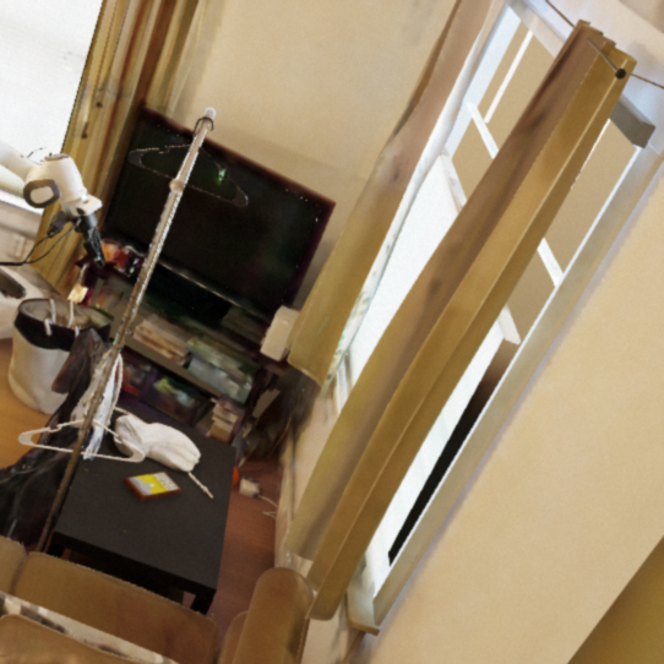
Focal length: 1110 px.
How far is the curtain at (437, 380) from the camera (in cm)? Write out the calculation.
Physical span ≈ 164.4 cm
Edges: (319, 619), (607, 38)
Span in pixels = sqrt((607 - 319)^2 + (619 - 38)^2) = 648 px
Distance from the camera = focal length * physical span / span in pixels = 1110 * 164.4 / 648 = 281.6 cm
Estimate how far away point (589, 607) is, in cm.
203.4
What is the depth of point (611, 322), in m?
2.36
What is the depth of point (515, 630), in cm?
229.7
